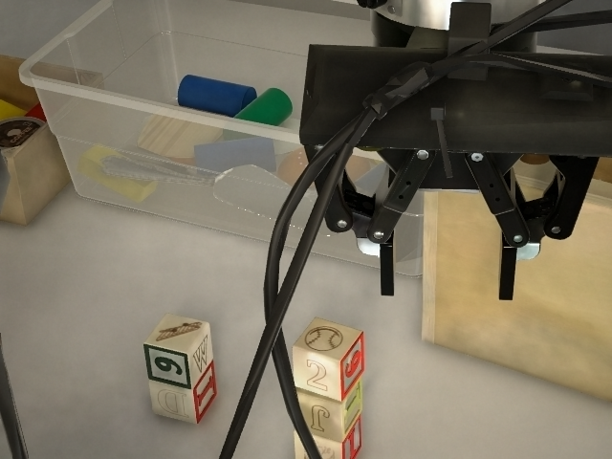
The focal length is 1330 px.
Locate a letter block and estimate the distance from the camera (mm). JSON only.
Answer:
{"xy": [339, 414], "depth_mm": 745}

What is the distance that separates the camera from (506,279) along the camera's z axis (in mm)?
681

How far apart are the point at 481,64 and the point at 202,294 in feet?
1.46

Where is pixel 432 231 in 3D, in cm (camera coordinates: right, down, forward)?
(7.8, 0.1, 81.7)

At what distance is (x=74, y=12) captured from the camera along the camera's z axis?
128.5 centimetres

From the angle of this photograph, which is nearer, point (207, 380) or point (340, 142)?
point (340, 142)

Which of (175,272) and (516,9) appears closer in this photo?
(516,9)

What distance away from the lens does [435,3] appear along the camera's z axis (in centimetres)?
55.0

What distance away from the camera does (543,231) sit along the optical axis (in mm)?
663

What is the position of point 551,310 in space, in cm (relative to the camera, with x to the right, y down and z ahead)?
(14.8, 4.9, 80.3)

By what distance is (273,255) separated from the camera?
505 mm

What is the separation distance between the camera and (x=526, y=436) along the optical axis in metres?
0.80

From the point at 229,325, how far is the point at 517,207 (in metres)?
0.30

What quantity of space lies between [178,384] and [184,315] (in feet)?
0.36

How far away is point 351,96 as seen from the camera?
0.53 m

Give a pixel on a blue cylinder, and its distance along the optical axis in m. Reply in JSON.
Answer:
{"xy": [206, 88], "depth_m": 1.089}

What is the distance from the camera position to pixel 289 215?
1.648 feet

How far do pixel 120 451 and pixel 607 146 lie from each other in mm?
402

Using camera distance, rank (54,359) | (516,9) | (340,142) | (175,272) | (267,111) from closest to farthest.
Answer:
(340,142)
(516,9)
(54,359)
(175,272)
(267,111)
